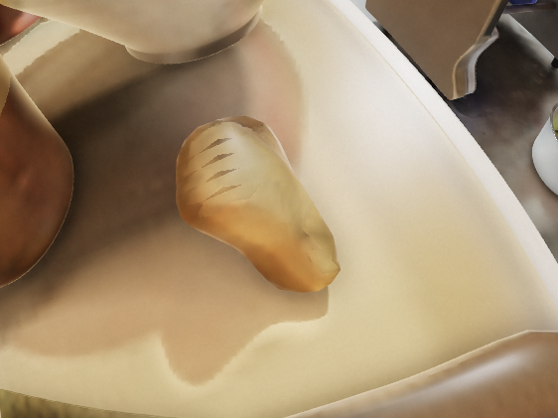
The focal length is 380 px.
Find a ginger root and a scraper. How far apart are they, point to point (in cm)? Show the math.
Ginger root: at (264, 208), depth: about 8.4 cm
Scraper: at (522, 404), depth: about 6.9 cm
Gap in the image plane: about 7.6 cm
Depth gap = 8.4 - 6.9 = 1.5 cm
Total distance = sqrt(gap in the image plane^2 + depth gap^2) = sqrt(7.6^2 + 1.5^2) = 7.7 cm
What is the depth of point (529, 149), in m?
0.474
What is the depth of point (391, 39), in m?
0.598
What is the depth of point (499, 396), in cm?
7.1
